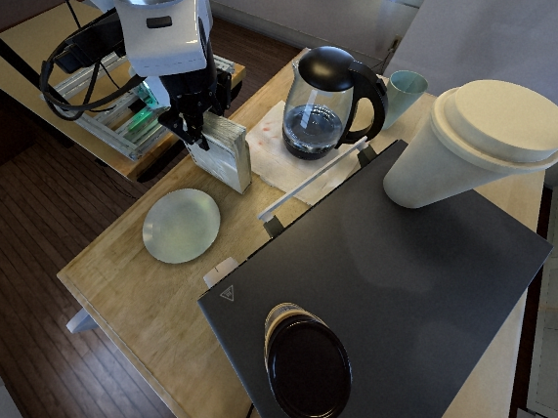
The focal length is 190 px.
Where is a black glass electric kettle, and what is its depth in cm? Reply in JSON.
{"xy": [319, 90], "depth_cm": 34.9}
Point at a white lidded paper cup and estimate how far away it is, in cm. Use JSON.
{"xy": [411, 172], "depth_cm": 19.6}
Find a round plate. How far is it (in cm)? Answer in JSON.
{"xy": [166, 238], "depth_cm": 42.9}
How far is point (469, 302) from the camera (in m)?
0.195
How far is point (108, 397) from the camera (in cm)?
96.9
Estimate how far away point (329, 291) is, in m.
0.201
